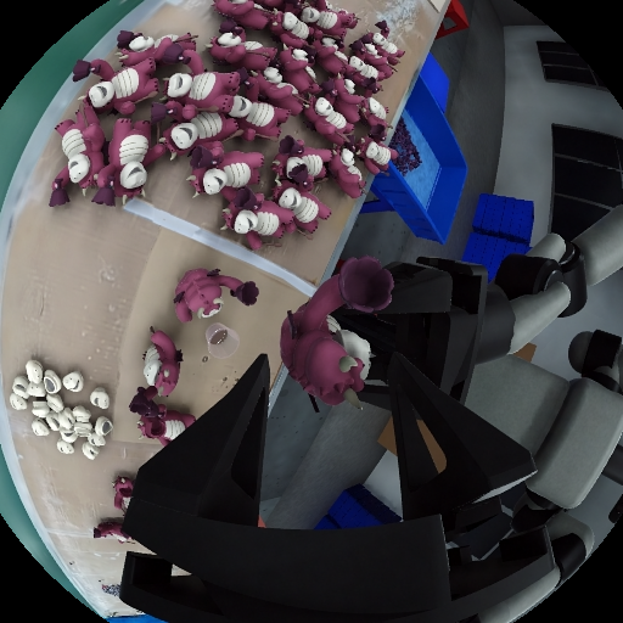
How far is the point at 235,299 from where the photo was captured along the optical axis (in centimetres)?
30.0

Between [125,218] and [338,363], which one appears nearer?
[338,363]

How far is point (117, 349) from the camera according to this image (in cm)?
22.7

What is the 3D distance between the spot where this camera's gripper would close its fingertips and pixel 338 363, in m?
0.020

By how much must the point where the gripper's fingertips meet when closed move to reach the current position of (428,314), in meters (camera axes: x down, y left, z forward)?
(-0.021, -0.081, 0.066)

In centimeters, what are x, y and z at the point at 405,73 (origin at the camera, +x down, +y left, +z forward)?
(-48.0, -19.0, 33.1)

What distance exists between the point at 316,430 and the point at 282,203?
189.8 centimetres

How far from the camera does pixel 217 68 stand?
180 mm

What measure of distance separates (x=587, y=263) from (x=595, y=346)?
24.9cm

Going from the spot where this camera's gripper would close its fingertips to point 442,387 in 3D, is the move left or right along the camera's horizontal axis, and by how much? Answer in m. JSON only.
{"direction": "right", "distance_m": 0.070}

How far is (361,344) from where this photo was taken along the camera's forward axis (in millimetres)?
107

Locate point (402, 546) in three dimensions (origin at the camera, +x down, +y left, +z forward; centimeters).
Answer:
(4.5, -1.7, 3.2)

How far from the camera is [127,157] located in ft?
0.498

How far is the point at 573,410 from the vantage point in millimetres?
212

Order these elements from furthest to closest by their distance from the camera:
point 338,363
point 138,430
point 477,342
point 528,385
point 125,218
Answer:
point 528,385 > point 138,430 > point 125,218 > point 477,342 > point 338,363

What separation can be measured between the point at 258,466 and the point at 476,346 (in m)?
0.136

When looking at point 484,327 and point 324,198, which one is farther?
point 324,198

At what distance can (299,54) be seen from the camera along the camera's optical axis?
19.2 cm

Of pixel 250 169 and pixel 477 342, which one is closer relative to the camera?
pixel 477 342

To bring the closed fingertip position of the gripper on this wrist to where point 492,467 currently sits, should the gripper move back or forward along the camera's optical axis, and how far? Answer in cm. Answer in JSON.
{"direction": "back", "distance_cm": 7.4}

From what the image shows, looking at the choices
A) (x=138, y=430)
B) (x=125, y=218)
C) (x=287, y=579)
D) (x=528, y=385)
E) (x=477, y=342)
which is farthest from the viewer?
(x=528, y=385)

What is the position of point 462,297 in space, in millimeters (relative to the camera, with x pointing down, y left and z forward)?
(-9, -94, 139)

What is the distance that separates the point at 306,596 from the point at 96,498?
1.579 ft

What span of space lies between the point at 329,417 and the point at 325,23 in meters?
2.099

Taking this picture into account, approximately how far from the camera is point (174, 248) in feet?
0.774

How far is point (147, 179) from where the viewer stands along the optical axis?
0.195m

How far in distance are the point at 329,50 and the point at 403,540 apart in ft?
1.328
